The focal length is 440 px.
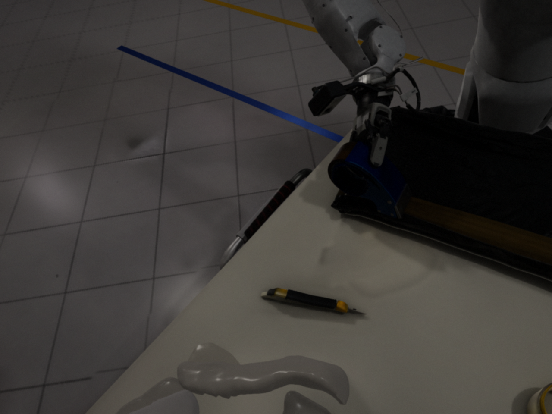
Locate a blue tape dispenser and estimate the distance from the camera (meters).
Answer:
(395, 193), 0.762 meters

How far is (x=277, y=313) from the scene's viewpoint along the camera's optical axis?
2.475ft

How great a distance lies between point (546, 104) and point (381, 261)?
62.8 cm

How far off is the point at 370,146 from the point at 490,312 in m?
0.332

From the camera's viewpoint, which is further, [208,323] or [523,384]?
[208,323]

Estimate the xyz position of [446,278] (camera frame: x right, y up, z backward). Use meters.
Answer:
(0.291, -0.122, -0.743)

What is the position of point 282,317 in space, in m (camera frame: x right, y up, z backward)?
(0.011, -0.190, -0.748)

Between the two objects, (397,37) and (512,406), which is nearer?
(512,406)

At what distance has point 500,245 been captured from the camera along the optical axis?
0.711 metres

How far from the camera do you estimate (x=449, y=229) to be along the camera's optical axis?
0.748 metres

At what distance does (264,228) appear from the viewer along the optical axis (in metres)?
0.869

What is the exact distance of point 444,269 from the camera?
754 mm

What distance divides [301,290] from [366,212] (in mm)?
189

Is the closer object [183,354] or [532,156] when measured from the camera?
[183,354]

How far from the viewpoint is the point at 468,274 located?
0.741 metres

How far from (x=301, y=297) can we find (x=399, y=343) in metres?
0.171

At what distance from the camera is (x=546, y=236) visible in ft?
2.315

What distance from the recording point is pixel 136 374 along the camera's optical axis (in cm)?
72.8
